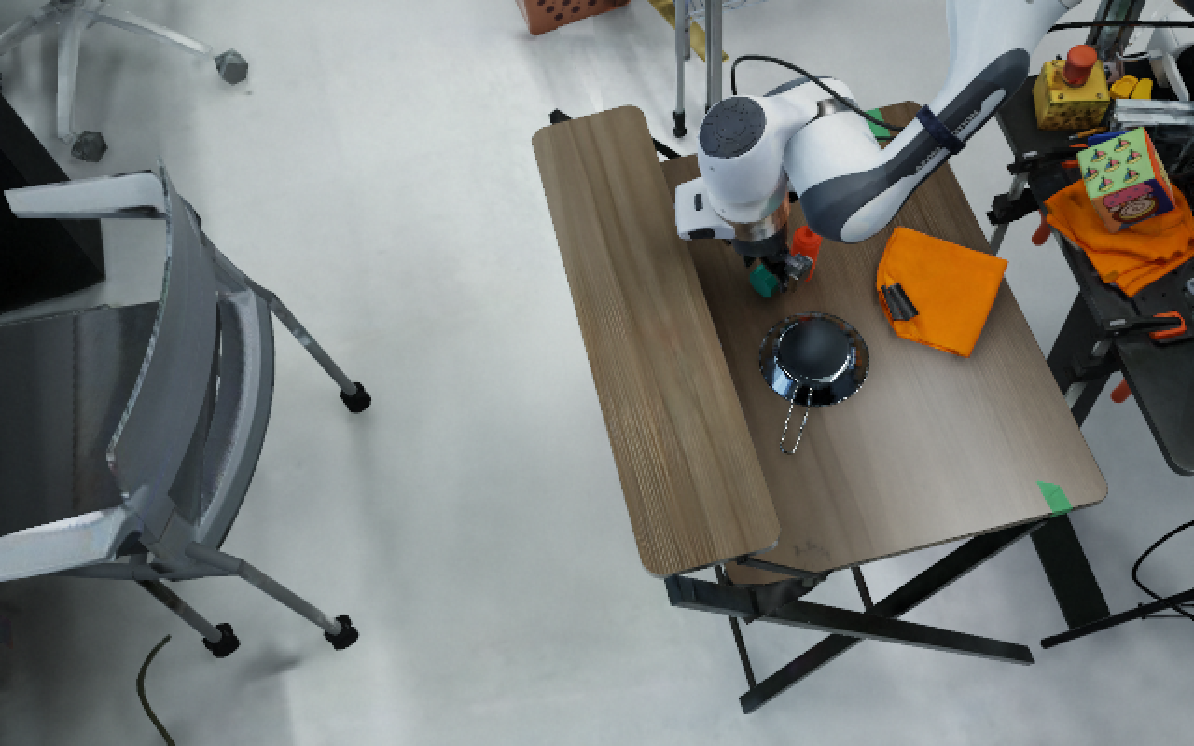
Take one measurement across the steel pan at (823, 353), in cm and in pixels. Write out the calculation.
True span ≈ 12.6 cm
Opposite edges: (764, 335), (833, 404)
Apparent span = √((833 − 764)² + (404 − 335)²) = 98 px
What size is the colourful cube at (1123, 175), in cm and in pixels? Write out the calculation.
True span ≈ 11.7 cm
Opposite edges: (1107, 132), (1141, 221)
Apparent span = √((1141 − 1107)² + (221 − 132)²) = 95 px
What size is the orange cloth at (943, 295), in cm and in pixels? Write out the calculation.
True span ≈ 14.5 cm
Opposite edges: (877, 274), (990, 310)
Apparent span = √((990 − 877)² + (310 − 274)²) = 119 px
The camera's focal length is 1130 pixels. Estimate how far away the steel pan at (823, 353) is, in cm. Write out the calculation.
Depth = focal length × true span ÷ apparent span = 1130 × 12.6 ÷ 98 = 145.3 cm
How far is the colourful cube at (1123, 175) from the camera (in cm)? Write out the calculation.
Depth = focal length × true span ÷ apparent span = 1130 × 11.7 ÷ 95 = 139.2 cm
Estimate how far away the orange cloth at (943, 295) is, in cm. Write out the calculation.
Depth = focal length × true span ÷ apparent span = 1130 × 14.5 ÷ 119 = 137.7 cm
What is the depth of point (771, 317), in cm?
145.9
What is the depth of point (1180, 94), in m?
1.461
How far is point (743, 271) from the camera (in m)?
1.497
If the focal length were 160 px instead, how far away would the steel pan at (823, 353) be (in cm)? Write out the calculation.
Depth = focal length × true span ÷ apparent span = 160 × 12.6 ÷ 98 = 20.6 cm
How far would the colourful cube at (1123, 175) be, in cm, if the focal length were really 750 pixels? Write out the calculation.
Depth = focal length × true span ÷ apparent span = 750 × 11.7 ÷ 95 = 92.4 cm
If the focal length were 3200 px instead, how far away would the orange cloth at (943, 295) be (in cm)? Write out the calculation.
Depth = focal length × true span ÷ apparent span = 3200 × 14.5 ÷ 119 = 389.9 cm
